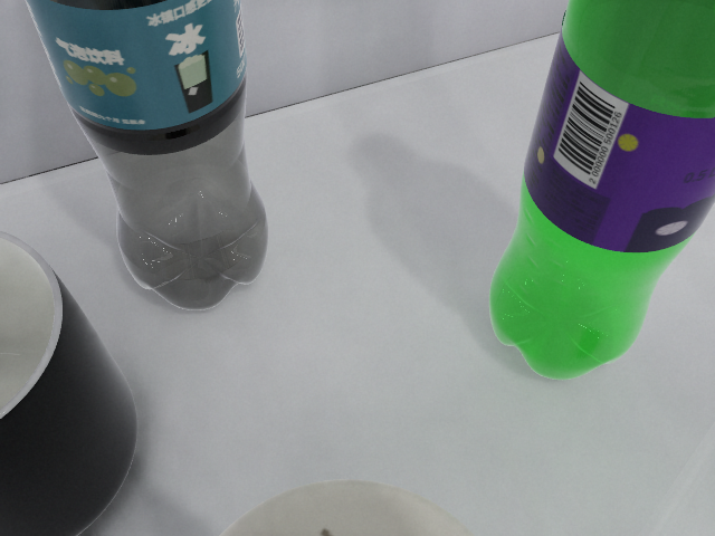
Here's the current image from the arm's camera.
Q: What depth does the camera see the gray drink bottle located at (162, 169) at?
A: 27.3 cm
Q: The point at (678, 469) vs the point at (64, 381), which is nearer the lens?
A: The point at (64, 381)
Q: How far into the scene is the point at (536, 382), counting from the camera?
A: 33.6 cm
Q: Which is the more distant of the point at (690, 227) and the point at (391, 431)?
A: The point at (391, 431)
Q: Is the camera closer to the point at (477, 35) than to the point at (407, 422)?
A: No
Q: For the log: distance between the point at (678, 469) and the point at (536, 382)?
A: 6.3 cm
